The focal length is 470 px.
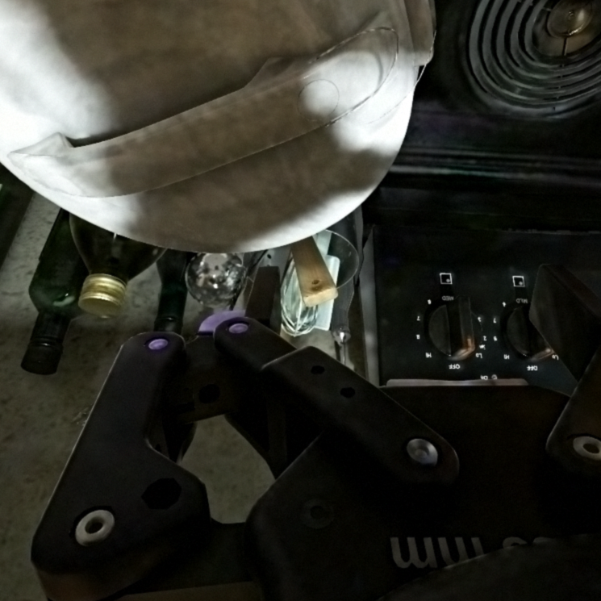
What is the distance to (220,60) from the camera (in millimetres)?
243

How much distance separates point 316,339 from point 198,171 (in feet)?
1.073

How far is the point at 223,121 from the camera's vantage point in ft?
0.759

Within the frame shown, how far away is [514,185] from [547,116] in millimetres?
81

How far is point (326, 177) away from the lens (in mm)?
299

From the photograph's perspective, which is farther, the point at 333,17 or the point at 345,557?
the point at 333,17

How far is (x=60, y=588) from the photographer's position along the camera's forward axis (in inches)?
2.62

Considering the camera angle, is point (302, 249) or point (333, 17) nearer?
point (333, 17)

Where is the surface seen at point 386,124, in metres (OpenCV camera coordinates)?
(0.050, -0.102, 0.268)

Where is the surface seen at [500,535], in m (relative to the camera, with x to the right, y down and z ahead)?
(0.029, 0.034, 0.068)

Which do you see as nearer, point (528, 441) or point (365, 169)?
point (528, 441)

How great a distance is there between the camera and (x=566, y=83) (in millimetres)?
450

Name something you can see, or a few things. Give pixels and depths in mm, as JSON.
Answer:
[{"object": "wooden utensil", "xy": [316, 284], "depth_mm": 358}, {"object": "whisk", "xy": [315, 310], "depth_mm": 475}]

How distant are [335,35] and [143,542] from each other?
217 mm

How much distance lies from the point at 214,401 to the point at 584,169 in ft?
1.920

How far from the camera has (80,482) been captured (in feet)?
0.251

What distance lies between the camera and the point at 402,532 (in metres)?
0.069

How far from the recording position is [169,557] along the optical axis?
0.072 metres
